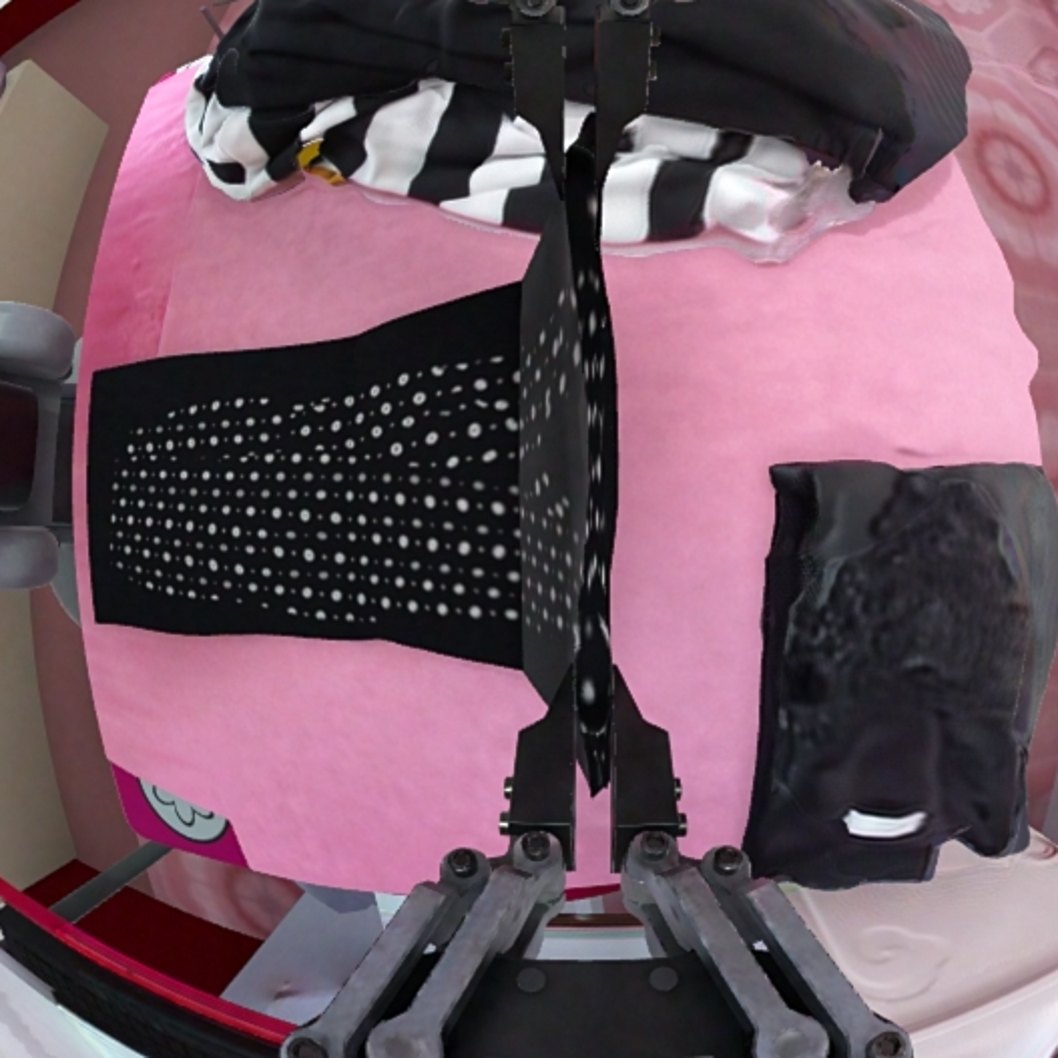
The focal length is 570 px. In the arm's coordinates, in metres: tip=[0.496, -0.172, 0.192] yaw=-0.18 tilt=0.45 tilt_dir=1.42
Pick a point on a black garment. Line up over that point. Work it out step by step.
Black garment: at (753, 55)
Spot straight below the gripper: (595, 583)
Error right in the picture ≈ 0.100 m
Error up in the picture ≈ 0.320 m
Picture right, in the arm's axes = (cos(yaw), sin(yaw)) = (cos(-0.18), sin(-0.18)) = (0.984, -0.179)
Picture up, in the arm's axes = (-sin(yaw), cos(yaw)) = (0.179, 0.984)
Move = error right · picture right + error up · picture up = 0.100 · (0.984, -0.179) + 0.320 · (0.179, 0.984) = (0.156, 0.297) m
Goal = tip + move = (0.496, -0.172) + (0.156, 0.297) = (0.652, 0.125) m
Length of the move = √(0.156² + 0.297²) = 0.335 m
Lined up to begin with (within 0.02 m)? 0.335 ≥ 0.02, so no
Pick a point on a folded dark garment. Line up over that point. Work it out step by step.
Folded dark garment: at (920, 691)
Spot straight below the gripper: (595, 583)
Error right in the picture ≈ 0.202 m
Error up in the picture ≈ -0.070 m
Picture right, in the arm's axes = (cos(yaw), sin(yaw)) = (cos(-0.18), sin(-0.18)) = (0.984, -0.179)
Picture up, in the arm's axes = (-sin(yaw), cos(yaw)) = (0.179, 0.984)
Move = error right · picture right + error up · picture up = 0.202 · (0.984, -0.179) + (-0.070) · (0.179, 0.984) = (0.186, -0.105) m
Goal = tip + move = (0.496, -0.172) + (0.186, -0.105) = (0.682, -0.277) m
Length of the move = √(0.186² + (-0.105)²) = 0.214 m
Lined up to begin with (within 0.02 m)? 0.214 ≥ 0.02, so no
